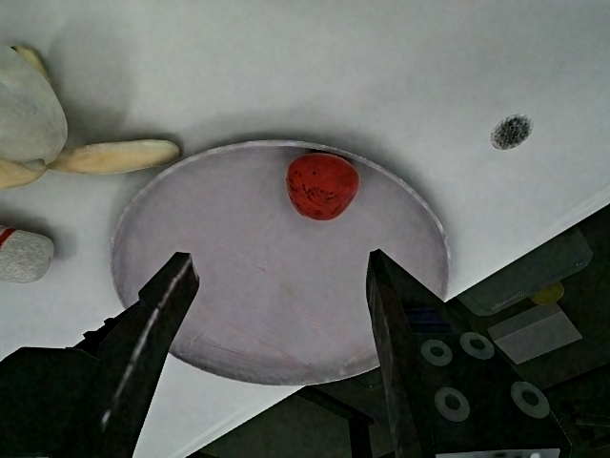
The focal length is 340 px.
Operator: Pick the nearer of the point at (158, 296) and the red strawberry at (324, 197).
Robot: The point at (158, 296)
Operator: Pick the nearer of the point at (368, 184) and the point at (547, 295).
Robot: The point at (368, 184)
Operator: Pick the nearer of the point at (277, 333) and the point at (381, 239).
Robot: The point at (381, 239)
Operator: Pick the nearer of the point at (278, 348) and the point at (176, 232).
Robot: The point at (176, 232)
